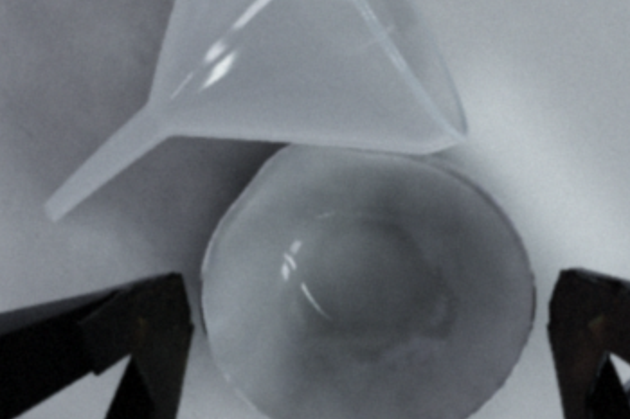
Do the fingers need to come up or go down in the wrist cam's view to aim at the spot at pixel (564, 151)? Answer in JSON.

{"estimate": "up"}

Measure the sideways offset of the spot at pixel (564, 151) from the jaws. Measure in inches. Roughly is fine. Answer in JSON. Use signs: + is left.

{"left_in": -2}

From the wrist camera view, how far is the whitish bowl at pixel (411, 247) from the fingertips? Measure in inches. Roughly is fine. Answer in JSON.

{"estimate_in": 1}

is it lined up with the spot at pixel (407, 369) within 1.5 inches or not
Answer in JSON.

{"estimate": true}

